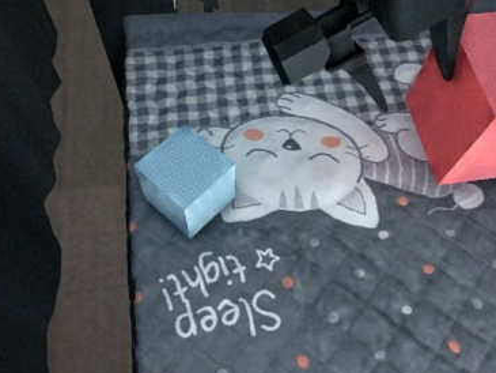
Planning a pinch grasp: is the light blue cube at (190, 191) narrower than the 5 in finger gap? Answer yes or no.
yes
